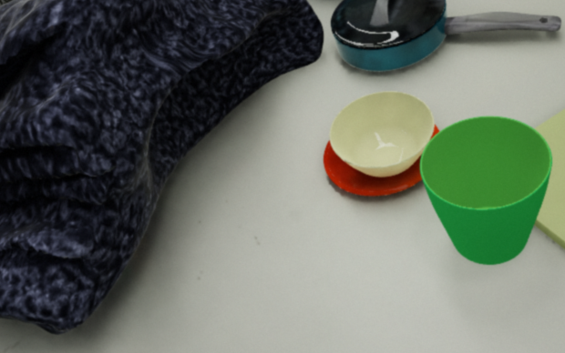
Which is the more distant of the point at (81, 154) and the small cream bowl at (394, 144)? It's the small cream bowl at (394, 144).
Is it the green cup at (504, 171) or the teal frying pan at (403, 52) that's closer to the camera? The green cup sits closer.
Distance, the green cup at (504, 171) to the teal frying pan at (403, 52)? Close to 18.4 centimeters.
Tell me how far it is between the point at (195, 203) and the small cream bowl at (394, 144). 18.2 centimeters or so.
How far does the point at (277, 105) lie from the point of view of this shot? 58.1 centimeters or so.
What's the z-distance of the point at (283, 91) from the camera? Around 59.2 centimeters.
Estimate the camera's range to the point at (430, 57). It's about 55.8 centimeters away.
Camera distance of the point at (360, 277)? Roughly 42.1 centimeters from the viewpoint.
